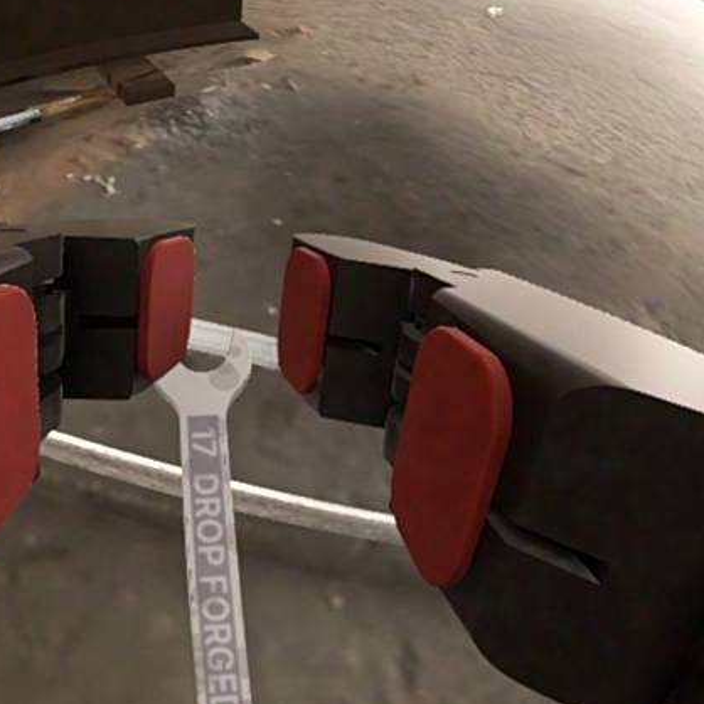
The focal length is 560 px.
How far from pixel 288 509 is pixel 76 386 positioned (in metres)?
0.074

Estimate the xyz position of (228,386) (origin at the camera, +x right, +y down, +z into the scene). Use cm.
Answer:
(-3.9, 1.1, 17.1)

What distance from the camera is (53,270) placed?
0.309 ft

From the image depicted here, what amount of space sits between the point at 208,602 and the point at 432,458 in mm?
92

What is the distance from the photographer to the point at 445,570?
70 millimetres

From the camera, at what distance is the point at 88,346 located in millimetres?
113

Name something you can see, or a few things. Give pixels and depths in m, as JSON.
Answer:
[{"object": "silver open end spanner", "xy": [218, 612], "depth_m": 0.136}]

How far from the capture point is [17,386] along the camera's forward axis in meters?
0.070

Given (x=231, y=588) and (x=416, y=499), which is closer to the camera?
(x=416, y=499)

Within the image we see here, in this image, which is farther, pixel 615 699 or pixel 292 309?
pixel 292 309

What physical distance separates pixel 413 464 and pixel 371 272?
5.0 centimetres

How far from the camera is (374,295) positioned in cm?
12.1

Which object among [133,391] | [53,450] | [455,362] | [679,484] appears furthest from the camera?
[53,450]

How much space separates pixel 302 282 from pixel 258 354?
8.1 centimetres

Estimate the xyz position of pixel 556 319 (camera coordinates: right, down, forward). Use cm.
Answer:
(3.1, -0.5, 7.9)

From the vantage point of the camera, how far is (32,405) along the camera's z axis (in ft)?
0.250

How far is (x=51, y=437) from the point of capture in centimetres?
15.3

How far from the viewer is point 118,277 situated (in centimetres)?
11.1
